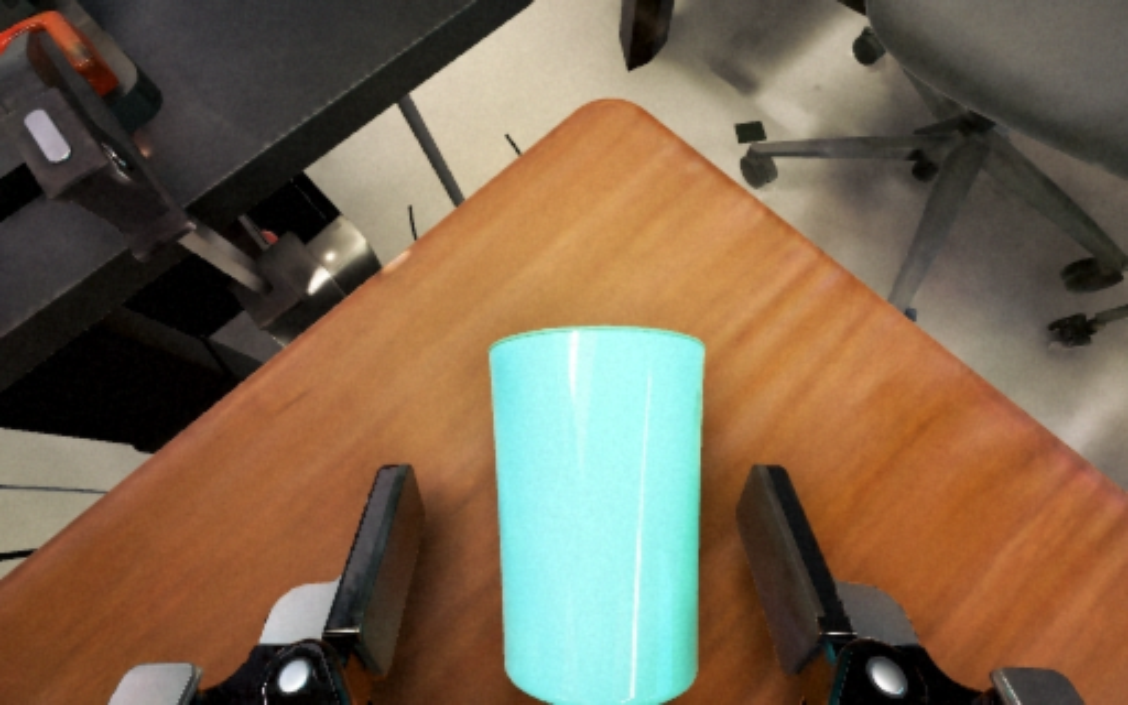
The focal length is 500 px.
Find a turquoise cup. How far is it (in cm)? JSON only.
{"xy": [613, 516], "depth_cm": 8.8}
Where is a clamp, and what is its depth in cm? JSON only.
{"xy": [64, 128], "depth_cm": 12.5}
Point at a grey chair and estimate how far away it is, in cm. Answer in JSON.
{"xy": [1067, 327], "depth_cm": 88.2}
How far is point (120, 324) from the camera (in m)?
0.29
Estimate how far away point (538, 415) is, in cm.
9.4
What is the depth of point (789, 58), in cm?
112.1
